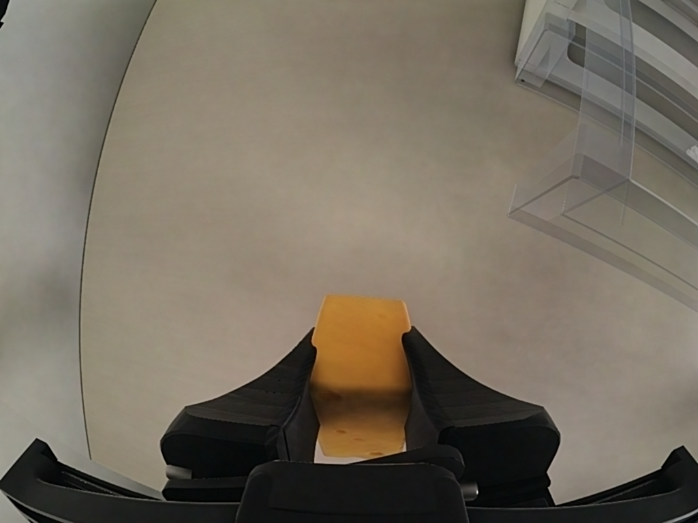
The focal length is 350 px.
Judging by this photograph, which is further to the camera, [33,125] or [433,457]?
[33,125]

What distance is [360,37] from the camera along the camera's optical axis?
0.25 metres

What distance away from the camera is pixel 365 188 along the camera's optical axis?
0.779 ft

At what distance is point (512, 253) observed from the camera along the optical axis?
0.729ft

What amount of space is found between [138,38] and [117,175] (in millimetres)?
170

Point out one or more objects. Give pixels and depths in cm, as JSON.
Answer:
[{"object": "yellow wedge", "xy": [354, 393], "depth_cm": 8.6}]

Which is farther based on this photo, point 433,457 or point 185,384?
point 185,384

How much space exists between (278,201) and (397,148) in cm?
9.4

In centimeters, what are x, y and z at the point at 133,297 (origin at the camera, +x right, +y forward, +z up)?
(-18.3, 25.5, -3.0)

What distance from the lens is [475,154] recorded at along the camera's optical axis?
0.23 m

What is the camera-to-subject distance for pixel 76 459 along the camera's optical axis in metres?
0.23

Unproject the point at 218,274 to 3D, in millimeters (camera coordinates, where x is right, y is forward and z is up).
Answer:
(-97, 246, -9)

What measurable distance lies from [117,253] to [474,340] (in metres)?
0.30

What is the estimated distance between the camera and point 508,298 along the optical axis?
22.1 cm

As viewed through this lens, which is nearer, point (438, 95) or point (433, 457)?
point (433, 457)

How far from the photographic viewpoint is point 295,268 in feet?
0.79

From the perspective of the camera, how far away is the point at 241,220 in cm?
24.7

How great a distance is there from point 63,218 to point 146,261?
99mm
